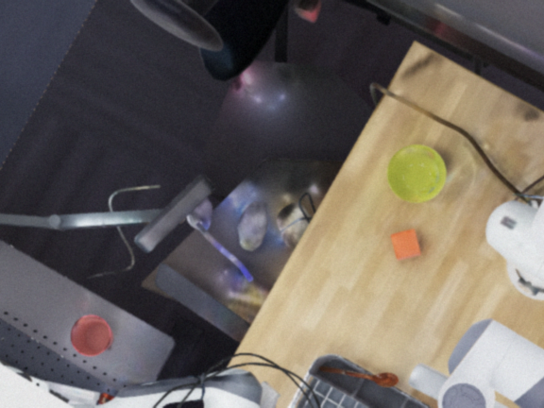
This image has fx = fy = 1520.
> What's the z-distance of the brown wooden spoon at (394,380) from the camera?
Around 9.6 feet.
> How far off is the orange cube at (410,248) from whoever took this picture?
10.2 feet.
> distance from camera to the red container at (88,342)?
About 10.6 feet.
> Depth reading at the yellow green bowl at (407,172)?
Roughly 10.5 feet.
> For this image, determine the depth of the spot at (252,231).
11.1 feet, roughly.
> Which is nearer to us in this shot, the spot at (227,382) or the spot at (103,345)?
The spot at (227,382).
